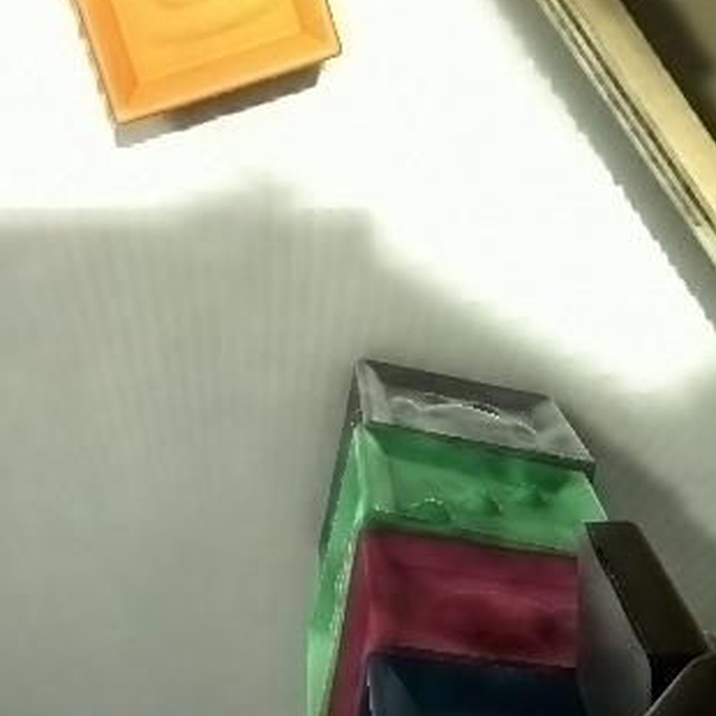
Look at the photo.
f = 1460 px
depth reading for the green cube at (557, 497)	33.3 centimeters
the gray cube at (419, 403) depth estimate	37.4 centimeters
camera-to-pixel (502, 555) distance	28.5 centimeters
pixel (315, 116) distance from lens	37.3 centimeters
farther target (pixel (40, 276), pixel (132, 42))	Pixel (40, 276)
